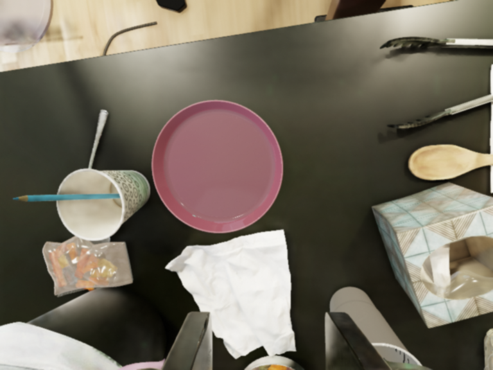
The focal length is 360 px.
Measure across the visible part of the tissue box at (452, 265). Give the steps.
True span ≈ 16.4 cm
Edge pixels: (428, 189), (468, 317)
Span in pixels = √((468 - 428)² + (317 - 189)²) = 134 px
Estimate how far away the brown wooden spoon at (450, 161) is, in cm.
47.6
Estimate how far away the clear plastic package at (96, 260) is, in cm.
56.6
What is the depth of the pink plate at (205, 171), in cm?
51.2
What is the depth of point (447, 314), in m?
0.39
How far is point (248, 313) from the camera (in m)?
0.54
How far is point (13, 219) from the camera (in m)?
0.58
